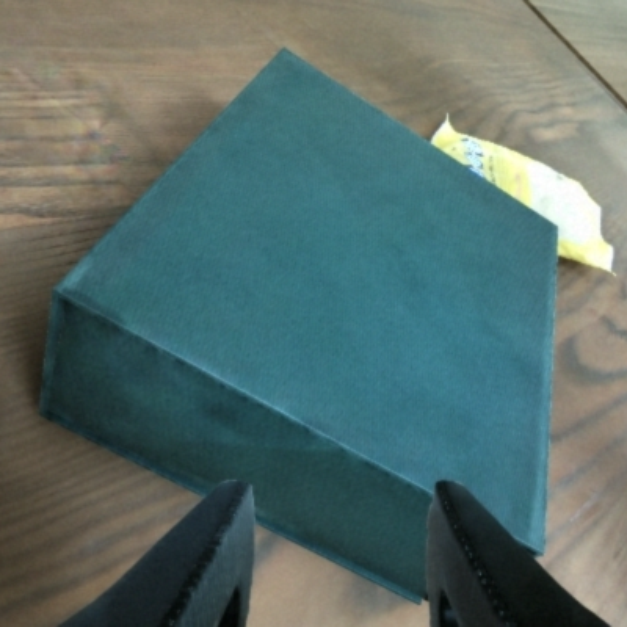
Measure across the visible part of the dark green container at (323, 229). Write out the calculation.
Actual size ≈ 18.2 cm
Edge pixels: (125, 213), (549, 425)
Size in the image = √((549 - 125)² + (425 - 213)²) = 474 px
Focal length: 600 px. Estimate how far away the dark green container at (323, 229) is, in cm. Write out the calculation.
Depth = focal length · actual size / size in the image = 600 · 18.2 / 474 = 23.0 cm
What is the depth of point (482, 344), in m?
0.258
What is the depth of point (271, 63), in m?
0.306
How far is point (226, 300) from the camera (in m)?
0.208
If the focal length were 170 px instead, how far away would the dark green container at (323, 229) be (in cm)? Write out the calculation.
Depth = focal length · actual size / size in the image = 170 · 18.2 / 474 = 6.5 cm
